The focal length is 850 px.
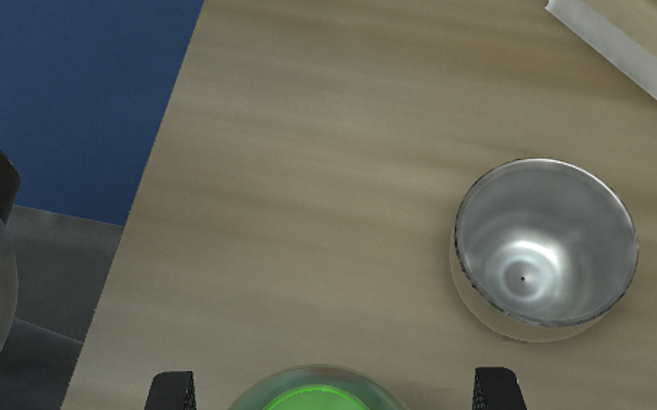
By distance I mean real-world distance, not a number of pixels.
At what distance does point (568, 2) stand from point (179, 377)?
1.209 ft

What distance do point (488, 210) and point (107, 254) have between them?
58.4 cm

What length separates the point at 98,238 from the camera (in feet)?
2.97

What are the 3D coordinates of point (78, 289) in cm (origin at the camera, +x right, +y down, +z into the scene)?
(-25.9, 8.8, 88.1)

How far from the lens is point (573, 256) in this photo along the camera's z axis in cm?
40.6

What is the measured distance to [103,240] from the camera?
0.91 meters

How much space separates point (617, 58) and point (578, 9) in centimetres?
3.4

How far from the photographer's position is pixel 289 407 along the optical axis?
7.11 inches

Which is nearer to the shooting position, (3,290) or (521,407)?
(521,407)

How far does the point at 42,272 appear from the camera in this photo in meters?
0.89

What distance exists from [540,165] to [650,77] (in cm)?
11.7

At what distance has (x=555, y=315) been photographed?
15.55 inches

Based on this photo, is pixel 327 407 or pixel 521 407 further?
pixel 327 407

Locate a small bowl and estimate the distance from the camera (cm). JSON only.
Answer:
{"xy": [513, 272], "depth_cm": 41.0}

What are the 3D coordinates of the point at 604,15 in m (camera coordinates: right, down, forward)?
(0.147, -0.101, 0.449)

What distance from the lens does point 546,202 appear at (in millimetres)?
405

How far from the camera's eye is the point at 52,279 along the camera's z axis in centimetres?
88.6
